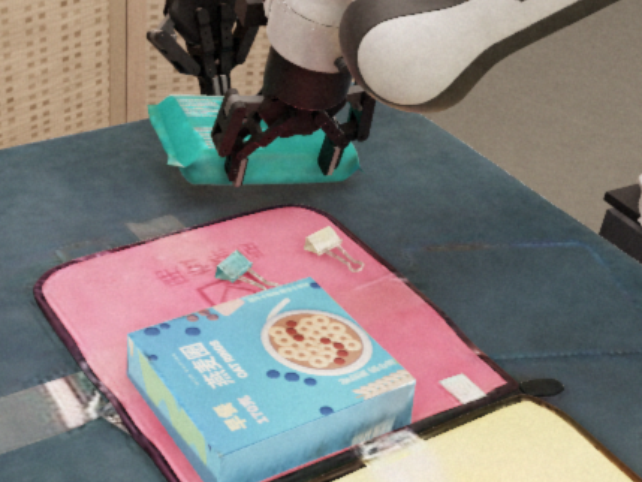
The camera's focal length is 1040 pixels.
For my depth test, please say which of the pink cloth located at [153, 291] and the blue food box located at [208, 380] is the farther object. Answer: The pink cloth
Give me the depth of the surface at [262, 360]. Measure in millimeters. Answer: Around 749 millimeters
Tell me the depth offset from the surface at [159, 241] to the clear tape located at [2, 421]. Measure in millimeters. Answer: Around -198 millimeters
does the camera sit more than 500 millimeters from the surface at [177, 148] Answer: Yes
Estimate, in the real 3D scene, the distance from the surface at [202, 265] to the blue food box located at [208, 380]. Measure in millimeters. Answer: Around 198 millimeters
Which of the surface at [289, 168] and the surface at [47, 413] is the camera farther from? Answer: The surface at [289, 168]
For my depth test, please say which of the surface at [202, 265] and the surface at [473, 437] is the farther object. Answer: The surface at [202, 265]
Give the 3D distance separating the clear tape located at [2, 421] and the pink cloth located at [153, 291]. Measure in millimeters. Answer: Around 185 millimeters
